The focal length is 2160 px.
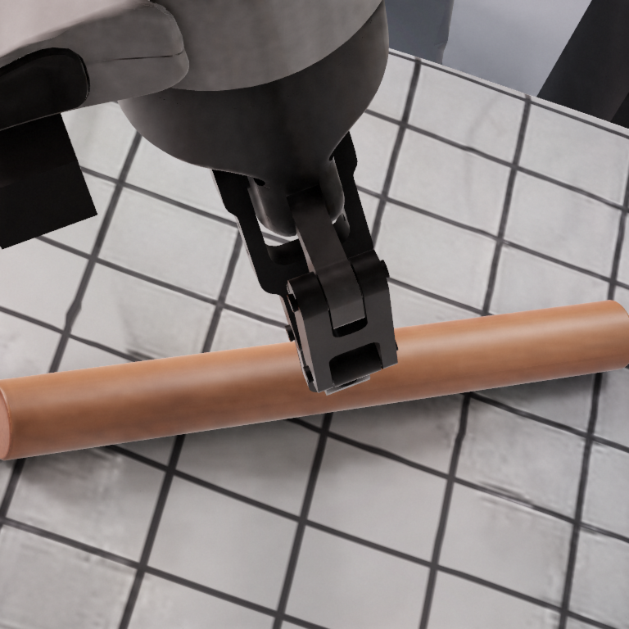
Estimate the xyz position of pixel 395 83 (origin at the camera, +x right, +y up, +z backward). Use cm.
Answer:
(3.2, 9.1, -85.1)

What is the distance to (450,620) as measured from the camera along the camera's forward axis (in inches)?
28.09

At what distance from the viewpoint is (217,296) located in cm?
76.5

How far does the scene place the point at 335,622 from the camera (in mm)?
700

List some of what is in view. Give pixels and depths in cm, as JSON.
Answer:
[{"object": "reddish-brown rod", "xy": [105, 409], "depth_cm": 69.2}]

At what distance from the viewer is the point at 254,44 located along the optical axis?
1.637ft

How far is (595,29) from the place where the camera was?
1223 mm

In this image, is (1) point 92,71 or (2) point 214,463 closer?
(1) point 92,71

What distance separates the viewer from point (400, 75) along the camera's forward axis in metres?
0.85

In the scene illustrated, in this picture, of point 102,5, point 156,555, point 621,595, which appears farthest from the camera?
point 621,595

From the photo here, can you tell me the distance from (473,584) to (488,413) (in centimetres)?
7.3

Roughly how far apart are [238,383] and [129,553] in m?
0.07

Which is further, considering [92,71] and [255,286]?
[255,286]

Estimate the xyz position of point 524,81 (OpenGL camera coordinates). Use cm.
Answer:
(13.5, 15.0, -139.0)

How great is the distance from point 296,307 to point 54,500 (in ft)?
0.54

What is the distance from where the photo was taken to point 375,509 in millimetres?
732

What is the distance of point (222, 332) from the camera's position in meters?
0.76

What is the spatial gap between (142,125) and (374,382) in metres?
0.20
